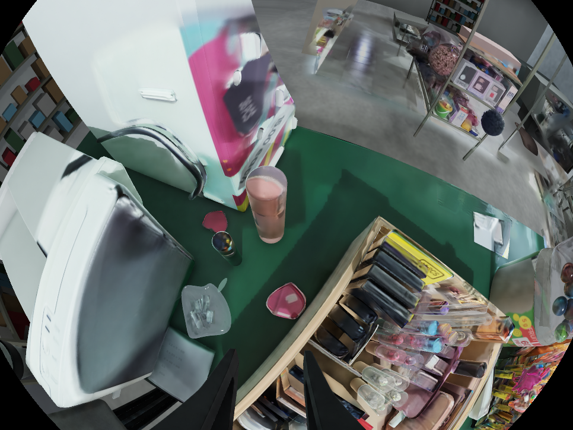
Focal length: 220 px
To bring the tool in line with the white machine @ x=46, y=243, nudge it left.
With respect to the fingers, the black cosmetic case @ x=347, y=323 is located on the right.
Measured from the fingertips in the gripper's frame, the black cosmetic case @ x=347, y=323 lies 3 in right, 3 in down and 3 in forward.
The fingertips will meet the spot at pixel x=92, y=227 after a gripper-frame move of 5 in left, 2 in up and 1 in forward.
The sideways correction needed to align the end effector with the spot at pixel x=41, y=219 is 9 in left.
